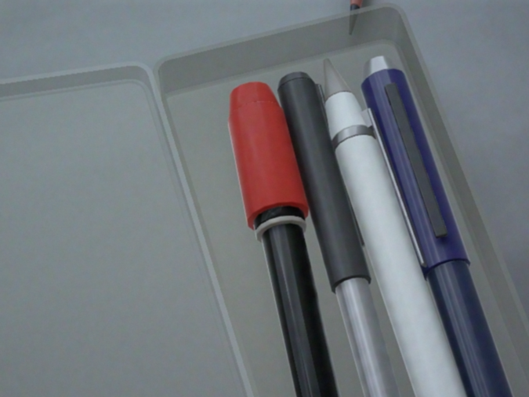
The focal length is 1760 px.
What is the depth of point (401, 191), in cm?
44.1
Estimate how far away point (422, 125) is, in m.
0.45
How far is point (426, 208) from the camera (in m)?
0.43
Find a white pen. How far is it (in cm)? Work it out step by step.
Position in the image: (347, 139)
Edge pixels: (372, 265), (422, 249)
Size in the image = √((422 - 372)² + (265 - 249)²) = 52 px
Real size ≈ 1.3 cm
Depth = focal length · real size / size in the image = 1760 · 1.3 / 52 = 44.0 cm
